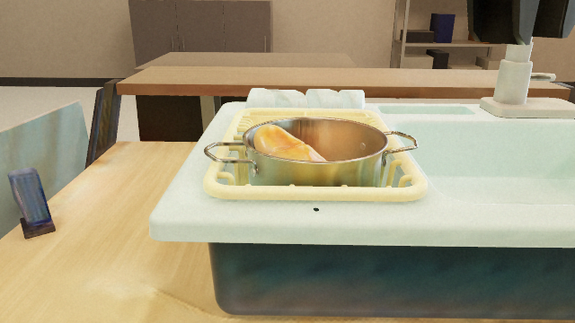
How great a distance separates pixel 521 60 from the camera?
1.332 ft

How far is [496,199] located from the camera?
1.198 feet

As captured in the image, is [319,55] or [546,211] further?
[319,55]

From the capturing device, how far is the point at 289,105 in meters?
0.42

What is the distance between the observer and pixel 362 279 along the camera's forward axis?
0.818 feet

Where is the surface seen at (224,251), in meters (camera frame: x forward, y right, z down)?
(0.243, -0.037, 0.052)

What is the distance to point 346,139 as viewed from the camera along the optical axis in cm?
32.4

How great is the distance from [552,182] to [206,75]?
18.13 inches

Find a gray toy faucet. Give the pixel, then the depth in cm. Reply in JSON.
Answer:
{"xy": [514, 82], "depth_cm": 41.1}

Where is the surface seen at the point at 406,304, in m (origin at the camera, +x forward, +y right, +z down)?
(0.257, 0.072, 0.087)

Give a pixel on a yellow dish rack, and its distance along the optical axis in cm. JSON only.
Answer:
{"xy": [363, 194], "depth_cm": 23.4}

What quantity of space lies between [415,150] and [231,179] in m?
0.21

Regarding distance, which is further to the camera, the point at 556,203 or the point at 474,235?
the point at 556,203

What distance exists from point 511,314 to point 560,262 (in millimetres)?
44

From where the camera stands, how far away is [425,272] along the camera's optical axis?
246 millimetres

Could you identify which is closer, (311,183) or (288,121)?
(311,183)

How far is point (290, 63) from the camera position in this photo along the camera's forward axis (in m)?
1.58

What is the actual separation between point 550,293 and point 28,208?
0.40 metres

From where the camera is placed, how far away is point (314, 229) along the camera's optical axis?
0.709ft
